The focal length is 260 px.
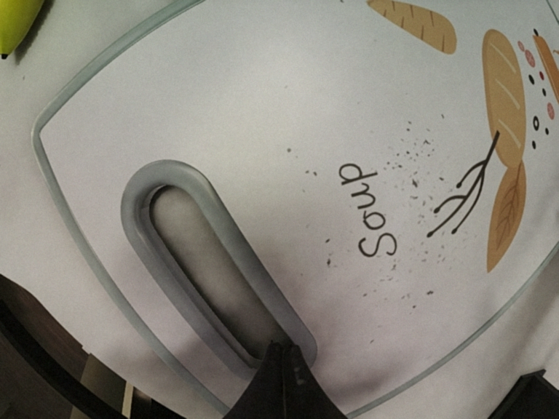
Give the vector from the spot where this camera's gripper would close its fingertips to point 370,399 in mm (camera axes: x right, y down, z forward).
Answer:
(52, 39, 7)

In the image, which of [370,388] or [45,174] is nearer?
[45,174]

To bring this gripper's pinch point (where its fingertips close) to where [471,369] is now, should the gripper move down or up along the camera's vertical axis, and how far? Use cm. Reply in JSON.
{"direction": "down", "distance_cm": 5.3}

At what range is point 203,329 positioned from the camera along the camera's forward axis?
0.316 ft

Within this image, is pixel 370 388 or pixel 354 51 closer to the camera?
pixel 354 51

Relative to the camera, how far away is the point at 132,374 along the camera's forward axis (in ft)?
0.371

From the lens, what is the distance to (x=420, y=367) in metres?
0.110

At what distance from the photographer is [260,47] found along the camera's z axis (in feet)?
0.267

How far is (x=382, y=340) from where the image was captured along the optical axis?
0.340 ft

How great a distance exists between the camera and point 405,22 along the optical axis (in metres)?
0.082

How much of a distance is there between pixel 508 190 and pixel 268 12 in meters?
0.138

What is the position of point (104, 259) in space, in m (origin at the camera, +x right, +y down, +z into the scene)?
(-0.072, 0.021, 0.090)

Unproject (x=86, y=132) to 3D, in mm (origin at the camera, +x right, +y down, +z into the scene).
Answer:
(-77, -31, 81)

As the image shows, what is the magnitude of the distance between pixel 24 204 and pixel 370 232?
0.174 metres

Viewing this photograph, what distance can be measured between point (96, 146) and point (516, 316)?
0.275 m

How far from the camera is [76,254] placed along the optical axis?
0.329 ft

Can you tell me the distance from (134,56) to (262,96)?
5.4 cm

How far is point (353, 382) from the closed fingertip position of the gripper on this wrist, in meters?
0.044

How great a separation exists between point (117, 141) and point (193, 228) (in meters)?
0.047

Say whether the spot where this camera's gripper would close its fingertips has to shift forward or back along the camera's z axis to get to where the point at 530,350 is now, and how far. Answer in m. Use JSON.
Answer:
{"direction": "forward", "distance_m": 0.036}

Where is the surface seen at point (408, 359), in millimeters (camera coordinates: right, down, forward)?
(67, 78, 108)

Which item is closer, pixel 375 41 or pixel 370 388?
pixel 375 41

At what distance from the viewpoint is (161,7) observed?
85 mm

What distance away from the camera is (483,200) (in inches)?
3.77

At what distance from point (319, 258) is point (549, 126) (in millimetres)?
167
